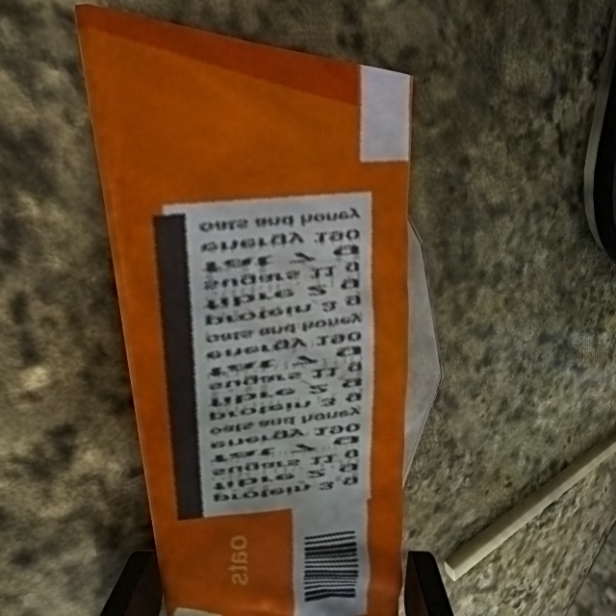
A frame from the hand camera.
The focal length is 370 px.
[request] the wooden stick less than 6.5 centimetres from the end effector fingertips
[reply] no
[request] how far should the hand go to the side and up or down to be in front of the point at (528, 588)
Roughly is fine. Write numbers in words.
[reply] right fifteen centimetres and down twelve centimetres
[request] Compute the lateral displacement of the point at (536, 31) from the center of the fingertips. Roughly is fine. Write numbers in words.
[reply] right nine centimetres
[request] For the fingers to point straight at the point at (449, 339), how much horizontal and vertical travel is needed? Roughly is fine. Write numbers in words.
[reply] right seven centimetres and up five centimetres
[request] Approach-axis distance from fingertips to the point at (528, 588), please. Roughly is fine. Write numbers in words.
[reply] nine centimetres
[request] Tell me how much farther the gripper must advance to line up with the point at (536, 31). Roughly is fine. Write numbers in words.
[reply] six centimetres
